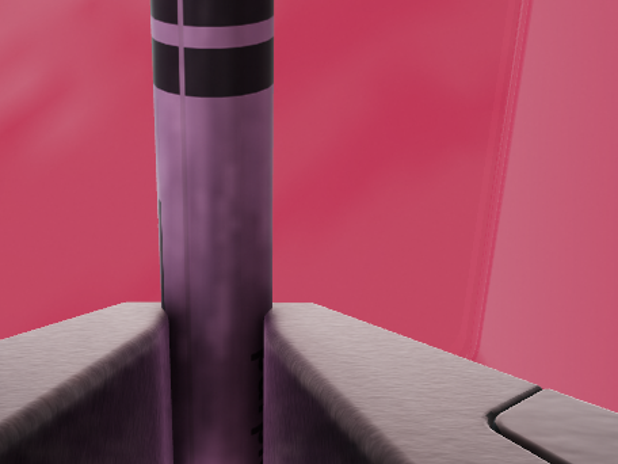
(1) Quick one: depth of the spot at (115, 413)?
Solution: I'd say 61mm.
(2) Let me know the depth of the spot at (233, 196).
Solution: Its depth is about 75mm.
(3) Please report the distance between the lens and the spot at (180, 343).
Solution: Its depth is about 80mm.
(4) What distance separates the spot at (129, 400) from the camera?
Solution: 64mm, roughly.
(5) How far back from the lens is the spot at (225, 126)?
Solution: Around 73mm.
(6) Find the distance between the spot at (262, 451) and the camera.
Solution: 85mm or so.
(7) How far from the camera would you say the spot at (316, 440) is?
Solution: It's 55mm away.
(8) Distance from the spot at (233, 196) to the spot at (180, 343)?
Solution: Close to 12mm.
